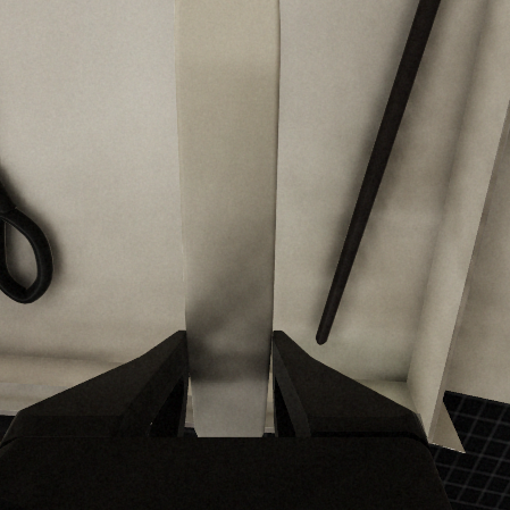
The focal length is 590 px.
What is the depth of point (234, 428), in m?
0.18
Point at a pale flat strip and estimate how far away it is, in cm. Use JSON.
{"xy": [219, 257], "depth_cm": 15.8}
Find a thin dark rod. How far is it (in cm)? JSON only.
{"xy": [350, 250], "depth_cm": 22.4}
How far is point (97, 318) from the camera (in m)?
0.24
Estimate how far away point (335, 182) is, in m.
0.22
